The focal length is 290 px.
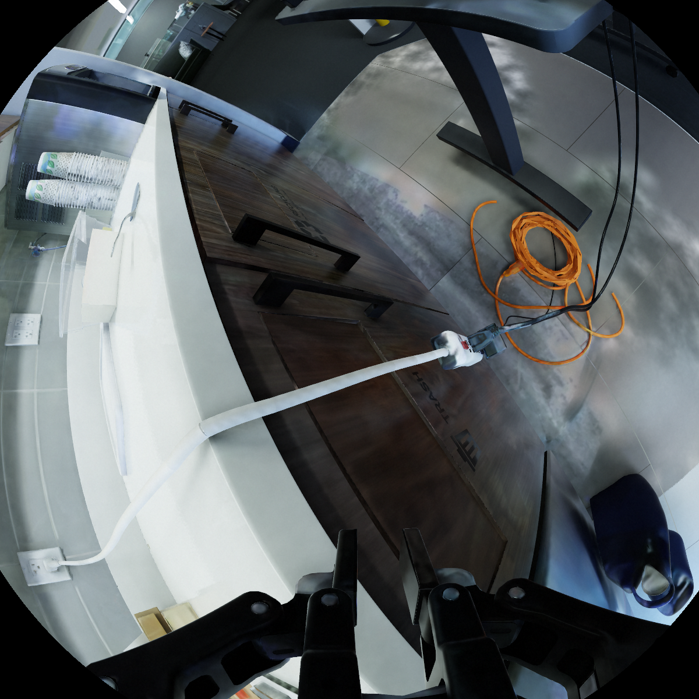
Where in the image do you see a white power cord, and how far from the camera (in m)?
(163, 471), 0.130 m

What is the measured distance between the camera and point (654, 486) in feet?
1.52

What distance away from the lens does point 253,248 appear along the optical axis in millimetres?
314

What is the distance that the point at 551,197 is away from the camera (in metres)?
0.58

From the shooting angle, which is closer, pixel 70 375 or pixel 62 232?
pixel 70 375

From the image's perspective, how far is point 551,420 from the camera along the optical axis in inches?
27.78

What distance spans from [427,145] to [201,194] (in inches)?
38.14

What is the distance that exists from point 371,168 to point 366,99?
1.550ft

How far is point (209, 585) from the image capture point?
0.580 ft

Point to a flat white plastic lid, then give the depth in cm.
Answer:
(109,374), 36.4 cm

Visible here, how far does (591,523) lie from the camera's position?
0.49 m

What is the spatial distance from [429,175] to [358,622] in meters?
1.17

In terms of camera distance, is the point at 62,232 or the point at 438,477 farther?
the point at 62,232

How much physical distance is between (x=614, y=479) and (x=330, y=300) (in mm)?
966

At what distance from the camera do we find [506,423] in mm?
521

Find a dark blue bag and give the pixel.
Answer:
[617,525]

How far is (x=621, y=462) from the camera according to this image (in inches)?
21.73

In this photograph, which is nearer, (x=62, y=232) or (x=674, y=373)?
(x=674, y=373)

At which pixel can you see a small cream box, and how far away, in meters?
(102, 272), 0.340 meters

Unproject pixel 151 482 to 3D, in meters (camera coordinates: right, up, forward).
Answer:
(-0.117, -0.079, 0.133)

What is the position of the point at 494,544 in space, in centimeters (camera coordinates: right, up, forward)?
(15.7, -21.6, 24.3)
